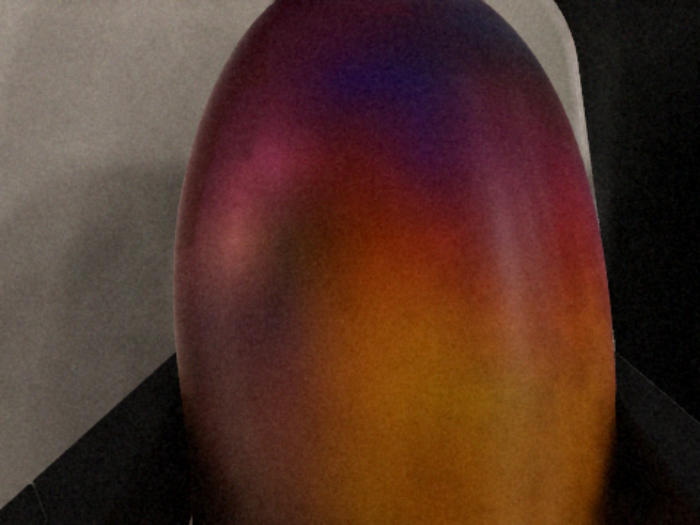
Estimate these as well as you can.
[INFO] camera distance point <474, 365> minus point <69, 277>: -3.4 in.
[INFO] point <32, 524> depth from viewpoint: 3.4 in.
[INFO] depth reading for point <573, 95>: 8.2 in.
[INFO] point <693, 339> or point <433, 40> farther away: Point <693, 339>.
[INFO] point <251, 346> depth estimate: 3.8 in.
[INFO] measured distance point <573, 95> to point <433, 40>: 4.5 in.
